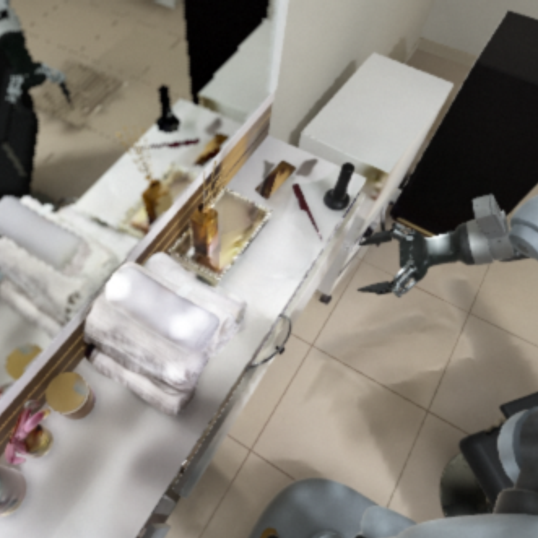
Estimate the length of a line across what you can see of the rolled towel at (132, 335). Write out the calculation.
Real size ≈ 23.6 cm
Opposite edges: (87, 308), (198, 375)
Apparent size = √((198 − 87)² + (375 − 308)²) = 130 px
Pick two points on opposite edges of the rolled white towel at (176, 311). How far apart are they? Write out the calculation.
Real size ≈ 20.4 cm
Opposite edges: (113, 275), (214, 333)
Apparent size = √((214 − 113)² + (333 − 275)²) = 116 px
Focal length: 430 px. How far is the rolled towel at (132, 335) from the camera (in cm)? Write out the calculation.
Distance = focal length × real size / apparent size = 430 × 23.6 / 130 = 78.1 cm
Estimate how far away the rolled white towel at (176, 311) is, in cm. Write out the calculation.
Distance = focal length × real size / apparent size = 430 × 20.4 / 116 = 75.6 cm
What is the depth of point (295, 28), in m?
1.034
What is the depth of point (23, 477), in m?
0.787
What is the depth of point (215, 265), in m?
1.005
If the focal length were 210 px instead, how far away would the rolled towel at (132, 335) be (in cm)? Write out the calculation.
Distance = focal length × real size / apparent size = 210 × 23.6 / 130 = 38.1 cm
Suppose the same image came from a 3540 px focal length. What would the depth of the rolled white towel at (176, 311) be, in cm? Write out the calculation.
Distance = focal length × real size / apparent size = 3540 × 20.4 / 116 = 622.6 cm
